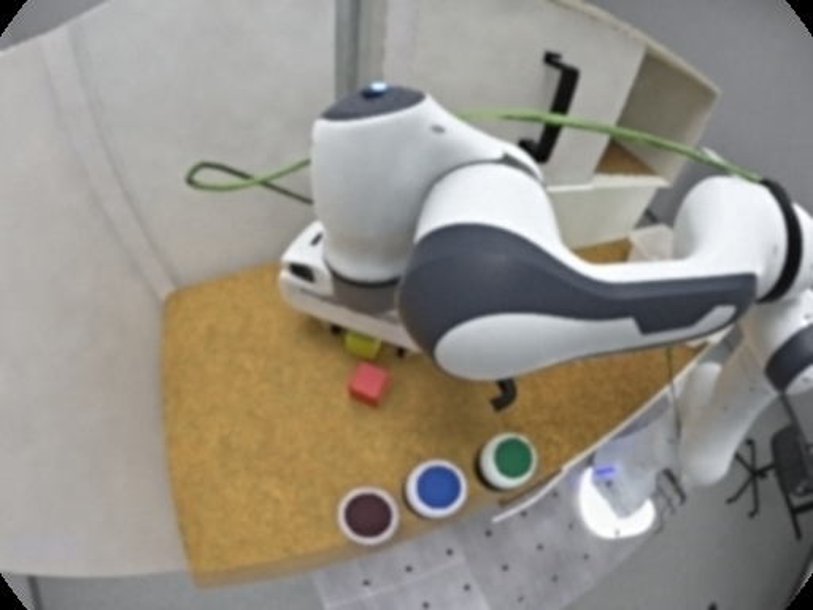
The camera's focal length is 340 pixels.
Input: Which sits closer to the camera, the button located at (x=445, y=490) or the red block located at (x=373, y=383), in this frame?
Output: The button
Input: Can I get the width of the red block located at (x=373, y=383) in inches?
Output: Approx. 1.5 inches
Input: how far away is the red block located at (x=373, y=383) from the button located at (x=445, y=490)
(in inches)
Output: Approx. 5.4 inches
